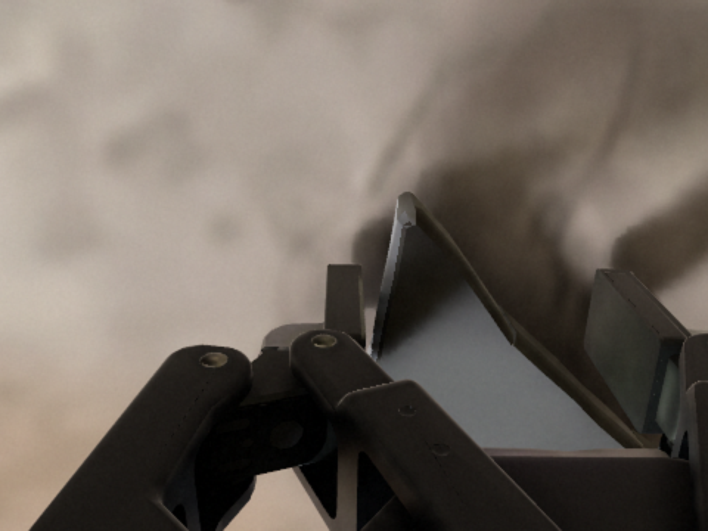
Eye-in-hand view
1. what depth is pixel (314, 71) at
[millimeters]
Close to 151 mm.
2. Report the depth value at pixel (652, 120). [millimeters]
158 mm or so.
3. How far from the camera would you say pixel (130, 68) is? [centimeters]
Roughly 15.0 cm.
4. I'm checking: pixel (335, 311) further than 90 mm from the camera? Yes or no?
Yes
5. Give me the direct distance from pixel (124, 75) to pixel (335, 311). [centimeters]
That's roughly 6.9 cm.
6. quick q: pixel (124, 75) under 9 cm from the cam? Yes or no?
No
